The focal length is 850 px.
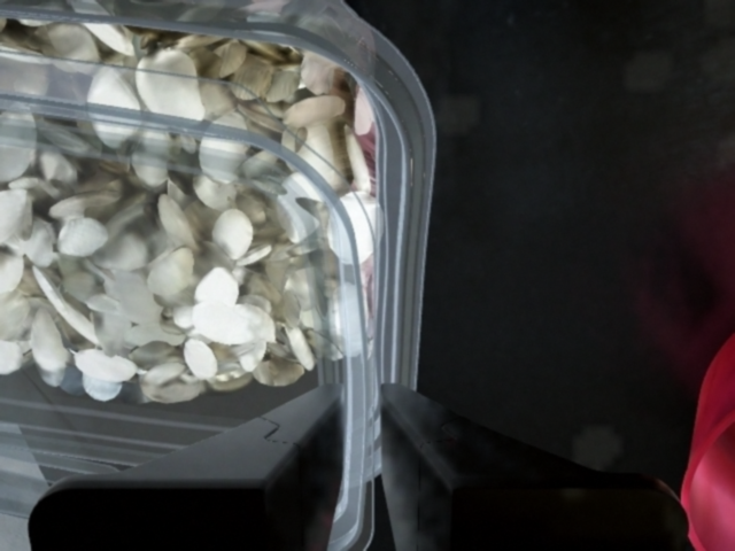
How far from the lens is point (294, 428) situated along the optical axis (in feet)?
0.430

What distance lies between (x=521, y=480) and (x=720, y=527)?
197mm

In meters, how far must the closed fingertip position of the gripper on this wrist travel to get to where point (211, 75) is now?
0.087

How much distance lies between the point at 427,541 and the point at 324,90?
12.3 cm

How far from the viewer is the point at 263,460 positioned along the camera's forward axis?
112 mm

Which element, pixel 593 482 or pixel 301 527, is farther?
pixel 301 527

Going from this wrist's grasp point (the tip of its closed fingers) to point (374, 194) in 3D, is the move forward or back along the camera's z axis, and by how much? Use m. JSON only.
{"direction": "forward", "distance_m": 0.035}

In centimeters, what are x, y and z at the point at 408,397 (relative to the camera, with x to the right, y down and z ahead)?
(0.7, 2.2, 15.7)

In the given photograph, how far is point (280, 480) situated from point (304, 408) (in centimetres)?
3.7

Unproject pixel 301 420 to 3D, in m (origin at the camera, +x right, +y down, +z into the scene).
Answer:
(-0.011, 0.023, 0.137)

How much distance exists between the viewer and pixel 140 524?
0.337ft

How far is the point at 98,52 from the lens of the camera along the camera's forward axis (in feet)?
0.667

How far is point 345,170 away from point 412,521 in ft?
0.335

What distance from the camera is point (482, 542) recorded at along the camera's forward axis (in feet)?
0.341

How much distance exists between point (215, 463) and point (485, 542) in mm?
36

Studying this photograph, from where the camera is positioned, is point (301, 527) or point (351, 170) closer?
point (301, 527)

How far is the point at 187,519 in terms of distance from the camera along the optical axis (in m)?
0.103

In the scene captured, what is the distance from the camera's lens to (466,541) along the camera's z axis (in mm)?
104

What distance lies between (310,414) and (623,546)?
56 millimetres

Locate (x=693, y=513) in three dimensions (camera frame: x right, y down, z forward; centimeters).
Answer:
(9.7, 7.1, 25.6)

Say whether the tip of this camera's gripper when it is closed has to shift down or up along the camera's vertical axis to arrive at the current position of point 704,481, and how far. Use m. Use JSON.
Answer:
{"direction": "down", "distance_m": 0.039}

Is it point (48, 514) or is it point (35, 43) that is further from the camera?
point (35, 43)

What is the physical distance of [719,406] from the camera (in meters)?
0.230

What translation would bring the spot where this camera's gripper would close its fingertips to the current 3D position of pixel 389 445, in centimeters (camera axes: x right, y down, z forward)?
(0.4, 0.5, -2.4)

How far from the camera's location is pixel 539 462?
111 millimetres

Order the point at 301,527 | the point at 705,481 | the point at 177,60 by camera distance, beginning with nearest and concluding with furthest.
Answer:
1. the point at 301,527
2. the point at 177,60
3. the point at 705,481

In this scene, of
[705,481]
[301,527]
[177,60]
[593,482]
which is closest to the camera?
[593,482]
